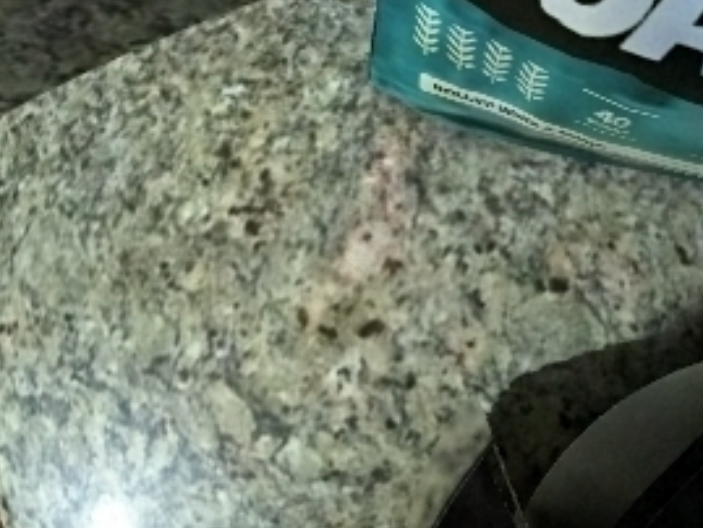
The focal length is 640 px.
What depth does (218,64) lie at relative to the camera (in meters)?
0.33

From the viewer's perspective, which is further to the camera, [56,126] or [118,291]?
[56,126]

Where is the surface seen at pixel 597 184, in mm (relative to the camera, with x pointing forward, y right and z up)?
(290, 118, 39)

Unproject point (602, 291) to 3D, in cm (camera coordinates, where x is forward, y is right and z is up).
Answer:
(27.9, 11.6, -1.3)

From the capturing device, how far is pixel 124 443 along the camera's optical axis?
0.29 m

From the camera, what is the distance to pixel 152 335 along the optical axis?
0.30 metres

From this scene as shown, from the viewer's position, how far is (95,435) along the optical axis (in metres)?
0.29

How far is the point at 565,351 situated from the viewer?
275 millimetres

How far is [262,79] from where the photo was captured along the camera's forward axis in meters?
0.32

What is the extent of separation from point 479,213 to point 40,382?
0.24 meters

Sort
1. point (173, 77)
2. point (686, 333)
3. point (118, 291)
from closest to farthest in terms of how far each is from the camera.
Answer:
1. point (686, 333)
2. point (118, 291)
3. point (173, 77)

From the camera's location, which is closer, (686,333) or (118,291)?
(686,333)

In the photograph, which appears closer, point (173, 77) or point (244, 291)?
point (244, 291)

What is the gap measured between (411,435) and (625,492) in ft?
0.49

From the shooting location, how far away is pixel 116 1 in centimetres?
29.4

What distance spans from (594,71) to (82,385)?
27.0cm

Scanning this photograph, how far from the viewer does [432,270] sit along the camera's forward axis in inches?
11.43

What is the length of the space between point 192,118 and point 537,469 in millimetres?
243

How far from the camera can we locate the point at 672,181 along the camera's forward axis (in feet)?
0.94

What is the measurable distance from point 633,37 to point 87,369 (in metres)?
0.28

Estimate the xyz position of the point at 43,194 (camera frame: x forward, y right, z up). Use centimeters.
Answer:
(32.5, -17.2, 3.8)

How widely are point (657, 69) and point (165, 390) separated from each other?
0.25 metres

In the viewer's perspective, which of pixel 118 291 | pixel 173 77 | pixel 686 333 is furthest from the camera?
pixel 173 77
